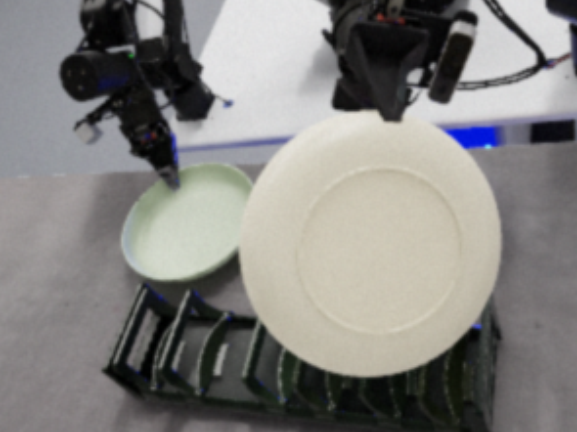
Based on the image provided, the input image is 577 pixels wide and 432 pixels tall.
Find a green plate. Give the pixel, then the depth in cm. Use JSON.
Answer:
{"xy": [161, 249], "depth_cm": 87.1}

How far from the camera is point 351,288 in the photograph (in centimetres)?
45.8

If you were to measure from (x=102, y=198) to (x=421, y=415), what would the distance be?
0.610 meters

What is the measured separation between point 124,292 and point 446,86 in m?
0.509

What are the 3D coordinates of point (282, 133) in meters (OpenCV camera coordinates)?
(-0.009, -0.121, 0.964)

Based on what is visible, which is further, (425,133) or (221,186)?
(221,186)

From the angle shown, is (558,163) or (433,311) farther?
(558,163)

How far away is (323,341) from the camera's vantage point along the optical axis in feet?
1.512

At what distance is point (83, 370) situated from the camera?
2.640 feet

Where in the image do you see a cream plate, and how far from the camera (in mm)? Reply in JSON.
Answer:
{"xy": [407, 219], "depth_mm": 458}

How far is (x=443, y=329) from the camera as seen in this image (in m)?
0.471

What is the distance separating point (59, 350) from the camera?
0.839 metres

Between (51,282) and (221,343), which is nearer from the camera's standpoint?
(221,343)

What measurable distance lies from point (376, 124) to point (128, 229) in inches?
20.53

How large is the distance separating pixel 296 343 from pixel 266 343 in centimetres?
27.0

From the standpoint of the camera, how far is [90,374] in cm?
79.6

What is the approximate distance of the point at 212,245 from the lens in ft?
2.781

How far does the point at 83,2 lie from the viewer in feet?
2.842

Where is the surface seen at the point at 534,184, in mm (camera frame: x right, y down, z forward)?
(278, -35, 749)
